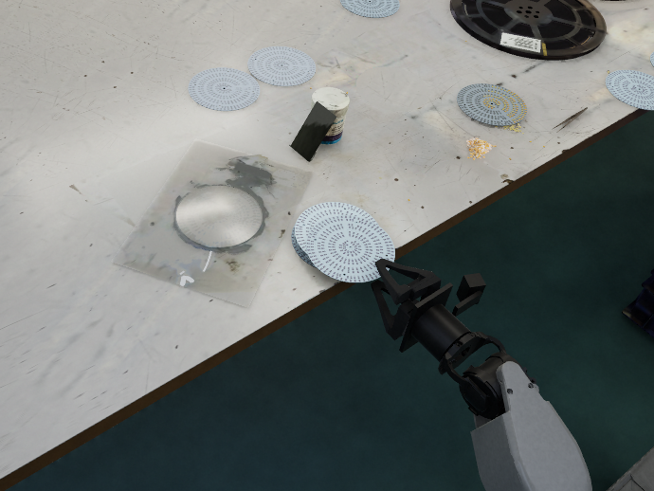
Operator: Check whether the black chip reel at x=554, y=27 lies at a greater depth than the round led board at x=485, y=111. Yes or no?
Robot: yes
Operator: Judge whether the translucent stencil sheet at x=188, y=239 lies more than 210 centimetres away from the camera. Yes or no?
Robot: no
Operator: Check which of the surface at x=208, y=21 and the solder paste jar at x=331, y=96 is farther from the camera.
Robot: the surface at x=208, y=21
